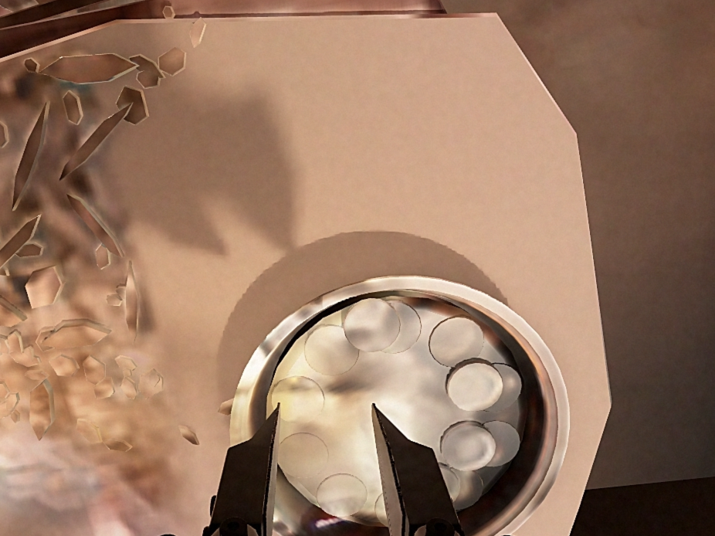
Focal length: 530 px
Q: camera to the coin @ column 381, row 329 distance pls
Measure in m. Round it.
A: 0.23 meters
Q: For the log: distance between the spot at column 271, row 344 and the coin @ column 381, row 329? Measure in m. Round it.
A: 0.05 meters
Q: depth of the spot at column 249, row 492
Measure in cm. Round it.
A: 12 centimeters
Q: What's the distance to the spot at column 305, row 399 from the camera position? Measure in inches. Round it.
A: 10 inches
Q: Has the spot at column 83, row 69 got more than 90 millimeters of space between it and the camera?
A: yep
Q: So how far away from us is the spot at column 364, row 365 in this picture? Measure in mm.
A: 241 millimeters
